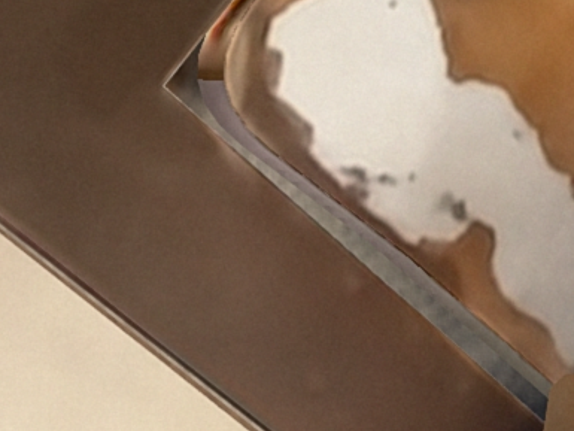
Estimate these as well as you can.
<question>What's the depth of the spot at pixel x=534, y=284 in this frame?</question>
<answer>326 mm</answer>
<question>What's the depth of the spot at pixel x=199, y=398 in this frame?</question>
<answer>1167 mm</answer>
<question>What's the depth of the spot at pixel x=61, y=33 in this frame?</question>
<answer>281 mm</answer>
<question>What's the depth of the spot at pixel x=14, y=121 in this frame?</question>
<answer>279 mm</answer>
